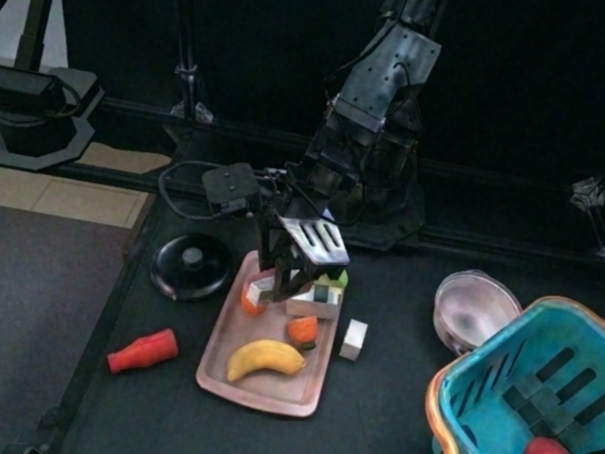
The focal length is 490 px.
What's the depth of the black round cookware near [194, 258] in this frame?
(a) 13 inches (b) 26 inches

(b) 26 inches

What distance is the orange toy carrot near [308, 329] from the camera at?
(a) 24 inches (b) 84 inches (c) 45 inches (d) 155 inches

(a) 24 inches

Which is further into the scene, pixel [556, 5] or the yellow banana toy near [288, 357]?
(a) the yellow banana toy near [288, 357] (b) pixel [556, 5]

(b) pixel [556, 5]

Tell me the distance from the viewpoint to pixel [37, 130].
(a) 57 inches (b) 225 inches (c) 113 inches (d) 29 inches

(d) 29 inches

